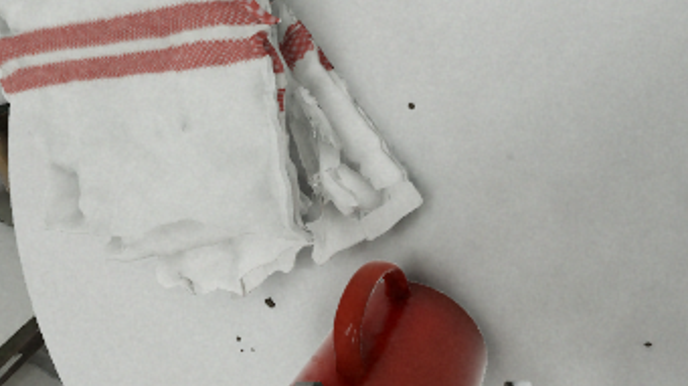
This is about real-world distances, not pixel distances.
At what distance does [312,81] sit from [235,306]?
0.555ft

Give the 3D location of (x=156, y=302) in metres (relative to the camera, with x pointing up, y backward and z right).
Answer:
(-0.070, -0.363, -0.118)

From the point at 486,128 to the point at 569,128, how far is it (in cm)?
3.3

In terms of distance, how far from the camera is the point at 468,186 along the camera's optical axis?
8.32 inches

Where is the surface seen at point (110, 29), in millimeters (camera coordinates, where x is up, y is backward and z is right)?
(68, -215, -90)

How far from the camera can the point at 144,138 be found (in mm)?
229

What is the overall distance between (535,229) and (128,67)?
186mm

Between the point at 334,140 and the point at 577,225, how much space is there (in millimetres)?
111

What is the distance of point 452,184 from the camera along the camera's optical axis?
21.5 cm

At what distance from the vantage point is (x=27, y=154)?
35.0 centimetres

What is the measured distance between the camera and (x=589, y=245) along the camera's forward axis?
7.74 inches

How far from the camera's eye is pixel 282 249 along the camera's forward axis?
0.855ft

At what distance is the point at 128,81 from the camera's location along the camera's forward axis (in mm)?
225

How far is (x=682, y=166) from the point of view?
164 mm

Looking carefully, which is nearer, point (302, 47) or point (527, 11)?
point (527, 11)
